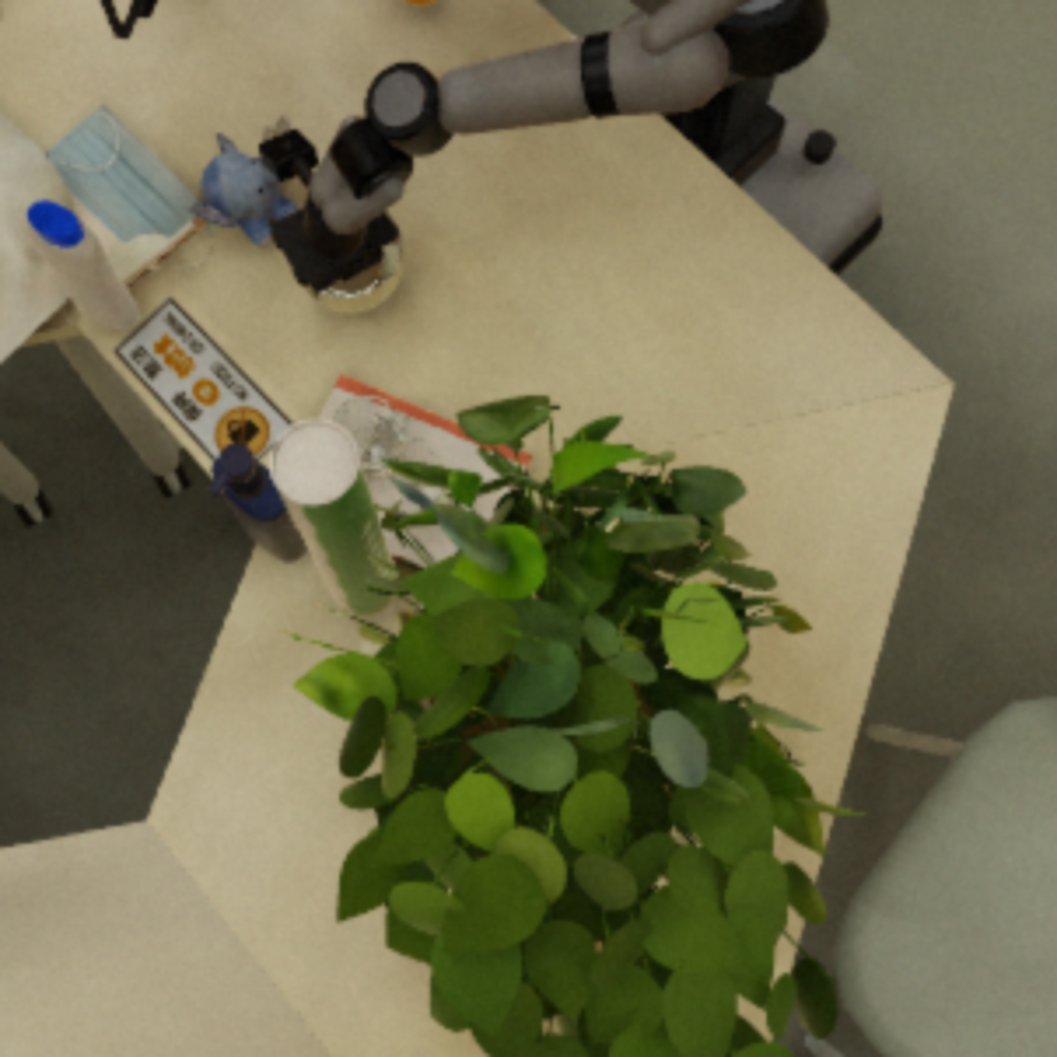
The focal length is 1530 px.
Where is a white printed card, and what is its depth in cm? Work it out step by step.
Position in the image: (180, 376)
Edge pixels: (175, 420), (244, 355)
Size in pixels = sqrt((244 - 175)**2 + (420 - 355)**2) = 95 px
True size ~ 9.9 cm
Depth = focal length * true size / size in pixels = 1530 * 9.9 / 95 = 159.4 cm
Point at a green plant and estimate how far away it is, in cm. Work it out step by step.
Position in the image: (516, 694)
Edge pixels: (339, 798), (792, 717)
Size in pixels = sqrt((792 - 339)**2 + (798 - 717)**2) = 460 px
True size ~ 34.8 cm
Depth = focal length * true size / size in pixels = 1530 * 34.8 / 460 = 115.7 cm
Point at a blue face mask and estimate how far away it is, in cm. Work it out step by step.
Position in the image: (141, 208)
Edge pixels: (91, 212), (153, 151)
Size in pixels = sqrt((153 - 91)**2 + (212 - 151)**2) = 87 px
True size ~ 9.4 cm
Depth = focal length * true size / size in pixels = 1530 * 9.4 / 87 = 165.3 cm
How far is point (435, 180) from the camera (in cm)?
160.9
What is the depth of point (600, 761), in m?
1.120
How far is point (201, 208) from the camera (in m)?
1.550
